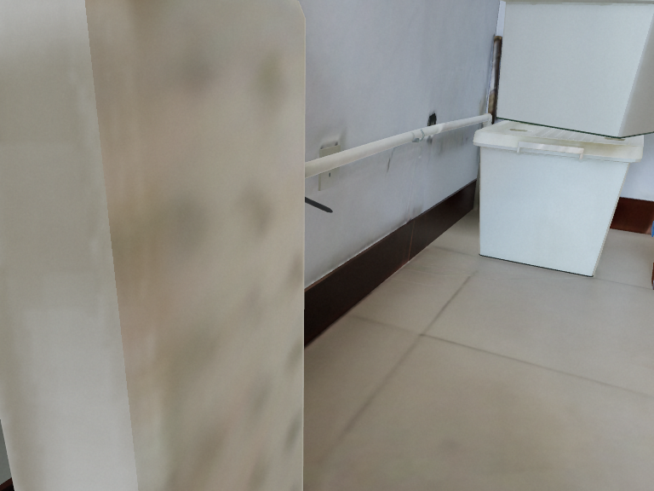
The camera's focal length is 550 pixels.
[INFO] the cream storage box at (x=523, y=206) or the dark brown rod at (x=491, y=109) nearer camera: the cream storage box
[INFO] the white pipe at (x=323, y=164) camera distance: 95 centimeters
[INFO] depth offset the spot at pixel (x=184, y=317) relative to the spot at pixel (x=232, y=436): -9 centimeters
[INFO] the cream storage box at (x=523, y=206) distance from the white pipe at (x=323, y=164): 87 centimeters
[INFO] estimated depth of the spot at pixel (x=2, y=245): 35 centimeters
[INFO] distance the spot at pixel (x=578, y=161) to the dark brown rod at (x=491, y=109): 73 centimeters
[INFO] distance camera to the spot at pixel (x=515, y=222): 163 centimeters
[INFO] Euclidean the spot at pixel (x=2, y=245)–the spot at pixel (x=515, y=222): 149 centimeters
